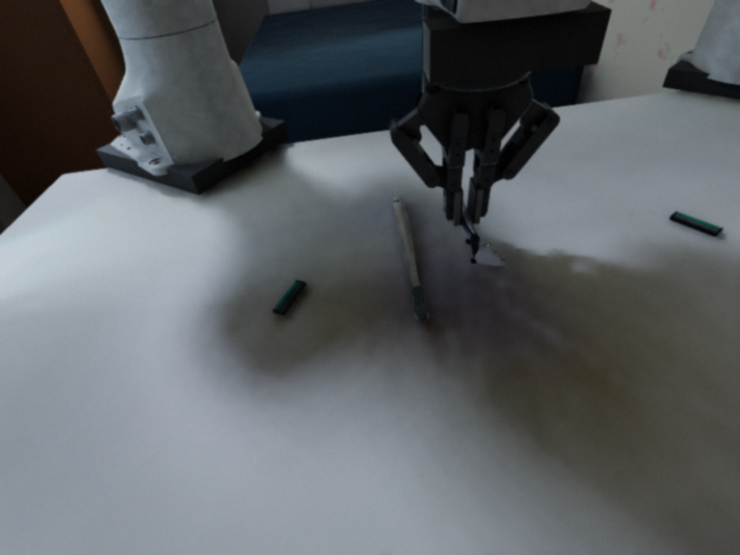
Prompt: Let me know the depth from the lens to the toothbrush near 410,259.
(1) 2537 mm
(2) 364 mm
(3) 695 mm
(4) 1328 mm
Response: (2) 364 mm

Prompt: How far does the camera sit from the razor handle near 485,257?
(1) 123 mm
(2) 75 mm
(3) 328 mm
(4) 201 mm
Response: (3) 328 mm

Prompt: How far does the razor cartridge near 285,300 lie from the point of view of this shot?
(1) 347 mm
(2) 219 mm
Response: (1) 347 mm

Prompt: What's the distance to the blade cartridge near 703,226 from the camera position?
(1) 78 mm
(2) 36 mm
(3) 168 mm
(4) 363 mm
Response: (4) 363 mm

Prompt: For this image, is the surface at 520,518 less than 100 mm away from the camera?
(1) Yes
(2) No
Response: (2) No

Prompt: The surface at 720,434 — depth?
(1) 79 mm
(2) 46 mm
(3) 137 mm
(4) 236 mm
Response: (4) 236 mm

